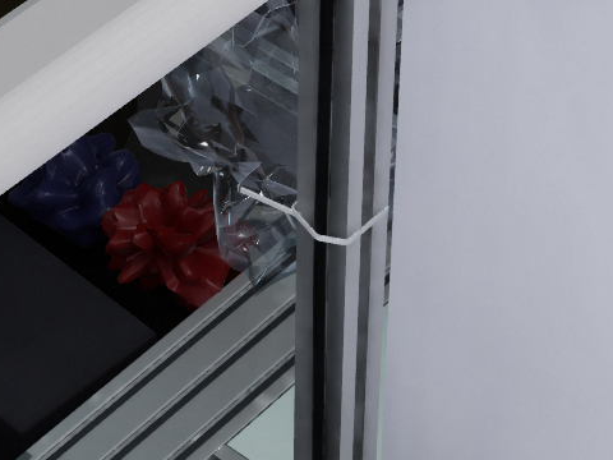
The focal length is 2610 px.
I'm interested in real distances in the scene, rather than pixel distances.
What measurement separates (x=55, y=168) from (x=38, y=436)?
0.197m

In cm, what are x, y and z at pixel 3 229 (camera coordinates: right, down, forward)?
(-20.6, 0.0, 177.5)

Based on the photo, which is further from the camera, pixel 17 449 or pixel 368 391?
pixel 17 449

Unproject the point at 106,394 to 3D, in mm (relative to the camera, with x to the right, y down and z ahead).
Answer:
(-126, 104, 1651)

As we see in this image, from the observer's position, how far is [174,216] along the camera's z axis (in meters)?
1.718

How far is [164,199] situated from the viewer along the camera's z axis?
1721 mm

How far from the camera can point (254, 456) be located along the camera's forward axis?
1.618 meters

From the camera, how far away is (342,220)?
1.140 m

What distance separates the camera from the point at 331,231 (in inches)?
45.30

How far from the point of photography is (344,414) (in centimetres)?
123.2

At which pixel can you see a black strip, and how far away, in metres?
[321,137], 1.106 metres

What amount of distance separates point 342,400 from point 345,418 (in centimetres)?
1.5

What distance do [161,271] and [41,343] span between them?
3.59 inches

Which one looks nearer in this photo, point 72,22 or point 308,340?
point 72,22

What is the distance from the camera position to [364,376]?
1.234 m

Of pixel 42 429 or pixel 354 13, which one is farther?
pixel 42 429

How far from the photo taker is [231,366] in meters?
1.669

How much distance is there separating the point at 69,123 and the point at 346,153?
1.313ft
